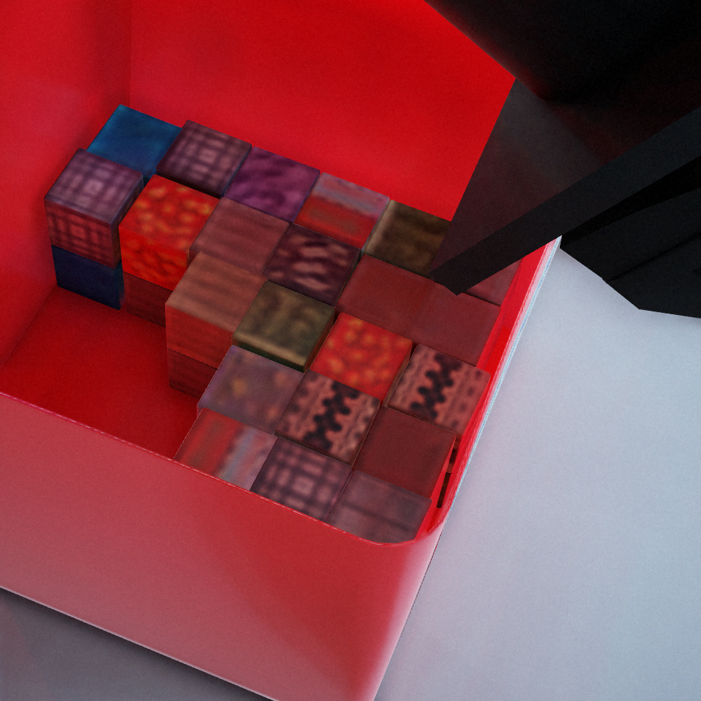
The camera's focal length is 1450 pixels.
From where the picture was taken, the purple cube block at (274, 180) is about 39.2 cm away.
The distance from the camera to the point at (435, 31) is 34.9 cm.
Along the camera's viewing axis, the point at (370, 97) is 37.4 cm out.
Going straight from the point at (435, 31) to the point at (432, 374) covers 8.4 cm.
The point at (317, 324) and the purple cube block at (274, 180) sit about 4.8 cm from each other.
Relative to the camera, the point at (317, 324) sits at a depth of 36.7 cm.
